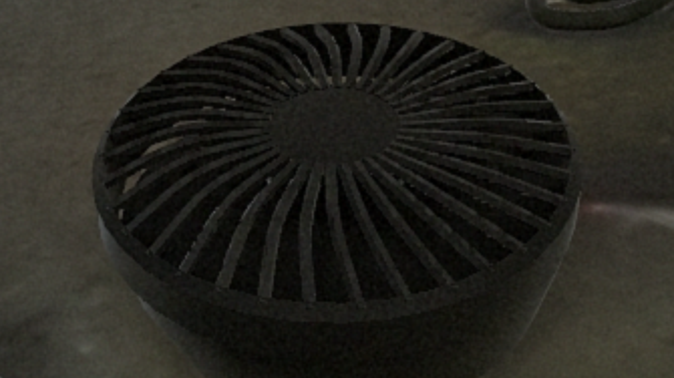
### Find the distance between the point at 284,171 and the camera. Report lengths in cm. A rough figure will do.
42 centimeters.

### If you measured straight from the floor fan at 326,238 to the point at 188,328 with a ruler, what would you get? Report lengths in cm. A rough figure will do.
7 centimeters.

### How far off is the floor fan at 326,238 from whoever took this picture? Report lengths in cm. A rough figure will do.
44 centimeters.

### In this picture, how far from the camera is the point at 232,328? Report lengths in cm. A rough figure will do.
39 centimeters.

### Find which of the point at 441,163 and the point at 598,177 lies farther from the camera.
The point at 598,177.

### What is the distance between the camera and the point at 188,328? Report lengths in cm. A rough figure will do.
40 centimeters.

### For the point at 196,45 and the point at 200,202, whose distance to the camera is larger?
The point at 196,45.

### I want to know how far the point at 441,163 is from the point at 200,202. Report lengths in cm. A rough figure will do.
10 centimeters.

